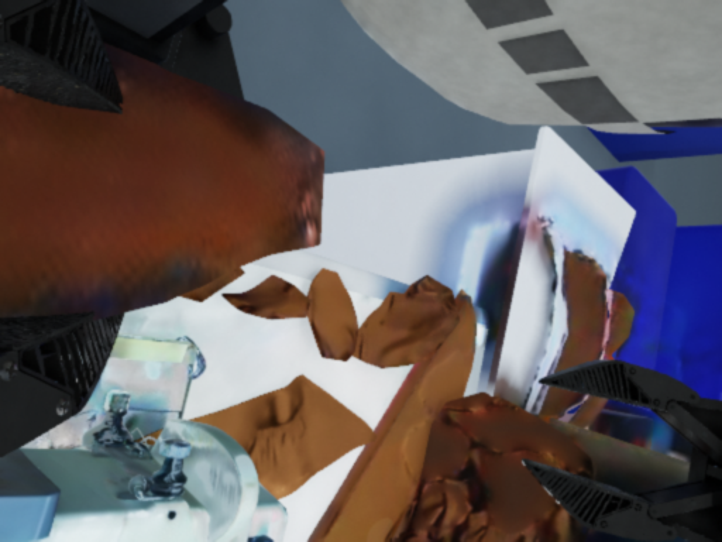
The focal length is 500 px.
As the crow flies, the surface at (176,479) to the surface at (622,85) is 25.3 centimeters.
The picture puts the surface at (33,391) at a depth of 12.4 centimeters.
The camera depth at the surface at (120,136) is 16.8 centimeters.
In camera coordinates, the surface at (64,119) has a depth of 16.2 centimeters.
